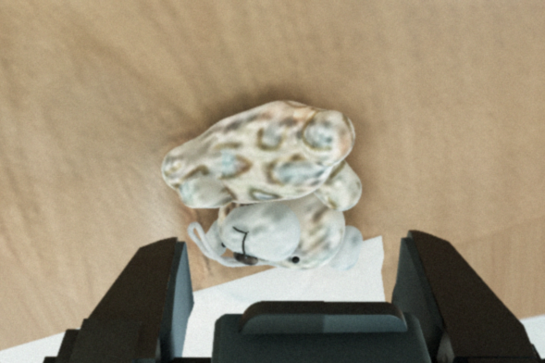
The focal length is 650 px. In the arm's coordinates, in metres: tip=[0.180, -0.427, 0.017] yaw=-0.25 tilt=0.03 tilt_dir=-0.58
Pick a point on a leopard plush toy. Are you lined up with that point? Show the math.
Leopard plush toy: pixel (301, 196)
Where the gripper would land: (276, 184)
Offset right in the picture ~ 0.008 m
Offset up in the picture ~ -0.008 m
Picture right, in the arm's axes = (cos(yaw), sin(yaw)) = (cos(-0.25), sin(-0.25)) = (0.969, -0.247)
Picture up, in the arm's axes = (-sin(yaw), cos(yaw)) = (0.247, 0.969)
Move = offset right * picture right + offset up * picture up = 0.008 * (0.969, -0.247) + (-0.008) * (0.247, 0.969) = (0.006, -0.010) m
New position = tip + move = (0.180, -0.427) + (0.006, -0.010) = (0.186, -0.437) m
Length of the move = sqrt(0.006**2 + (-0.010)**2) = 0.012 m
Lined up (within 0.02 m)? 0.012 < 0.02, so yes
